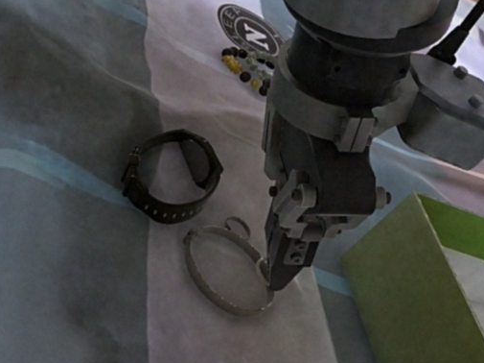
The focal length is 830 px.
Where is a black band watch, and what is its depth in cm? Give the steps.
Position in the image: (211, 166)
Opposite edges: (135, 147), (208, 201)
Size in the image = √((208 - 135)² + (201 - 147)²) = 91 px
Physical size ≈ 5.4 cm
Depth = focal length · physical size / size in the image = 830 · 5.4 / 91 = 49.3 cm
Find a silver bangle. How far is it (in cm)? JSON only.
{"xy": [239, 242], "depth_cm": 50.7}
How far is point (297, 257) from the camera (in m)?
0.42
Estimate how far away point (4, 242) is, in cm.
41.2
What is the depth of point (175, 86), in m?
0.59
